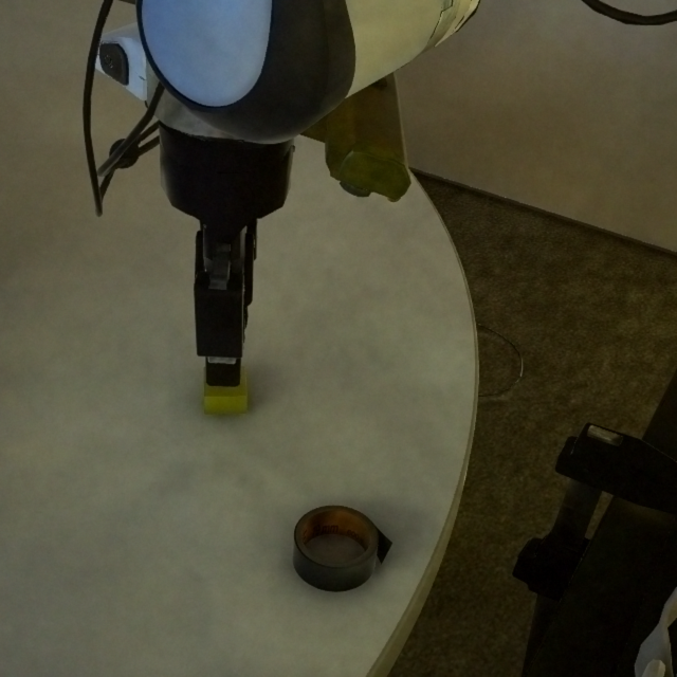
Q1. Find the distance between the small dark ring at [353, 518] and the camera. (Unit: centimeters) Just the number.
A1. 62.6

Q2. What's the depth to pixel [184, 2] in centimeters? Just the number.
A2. 40.8

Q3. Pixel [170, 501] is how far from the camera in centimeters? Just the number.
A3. 65.1

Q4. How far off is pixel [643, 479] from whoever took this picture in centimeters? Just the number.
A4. 61.1

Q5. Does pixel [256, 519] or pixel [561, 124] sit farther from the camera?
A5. pixel [561, 124]

